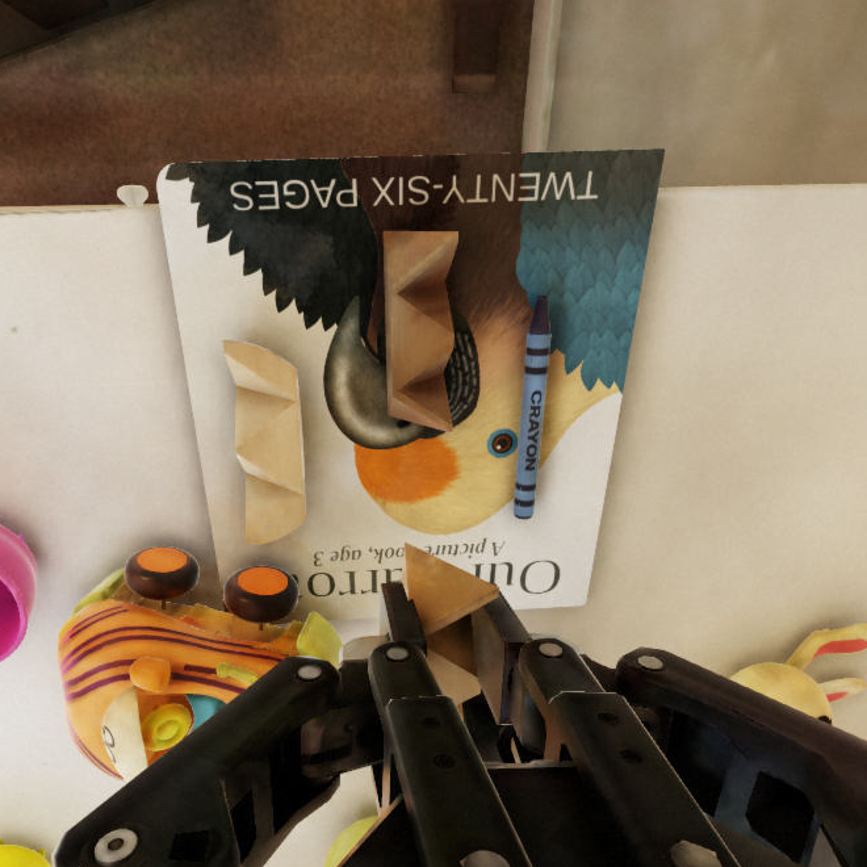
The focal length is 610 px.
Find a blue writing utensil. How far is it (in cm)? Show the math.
Pixel: (527, 485)
Edge pixels: (522, 519), (542, 295)
Span in pixels = √((542 - 522)² + (519 - 295)²) = 225 px
True span ≈ 8.5 cm
Depth = focal length · true span / span in pixels = 610 · 8.5 / 225 = 23.0 cm
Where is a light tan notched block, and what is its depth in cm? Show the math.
Pixel: (258, 453)
Edge pixels: (258, 345), (281, 537)
Span in pixels = √((281 - 258)² + (537 - 345)²) = 193 px
True span ≈ 6.9 cm
Depth = focal length · true span / span in pixels = 610 · 6.9 / 193 = 21.8 cm
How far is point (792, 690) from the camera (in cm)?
29.5
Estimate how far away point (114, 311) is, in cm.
21.9
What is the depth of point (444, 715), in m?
0.098
